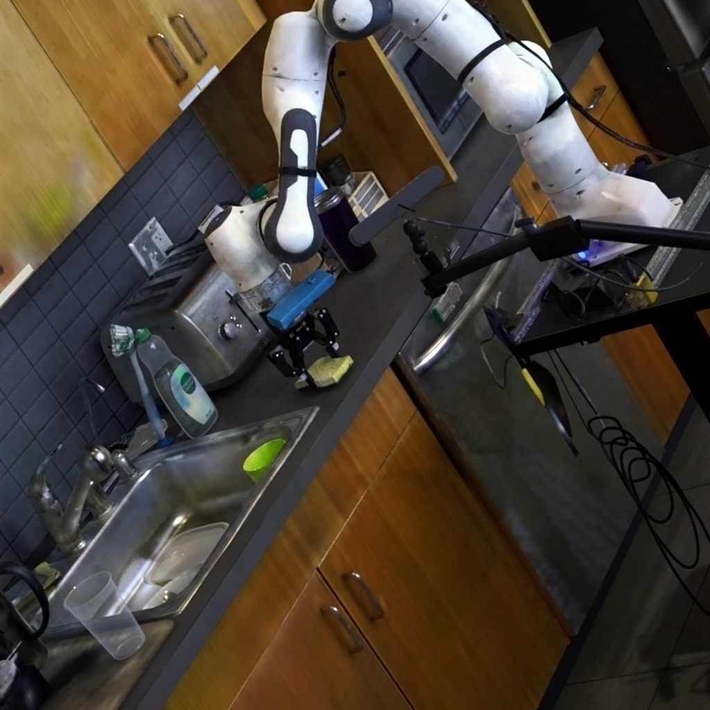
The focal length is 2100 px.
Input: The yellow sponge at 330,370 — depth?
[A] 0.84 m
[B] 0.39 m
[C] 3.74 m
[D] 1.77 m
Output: [C]
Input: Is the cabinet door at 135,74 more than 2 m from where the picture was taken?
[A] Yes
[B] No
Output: [A]
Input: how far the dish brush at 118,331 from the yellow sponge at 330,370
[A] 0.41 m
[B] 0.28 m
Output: [A]
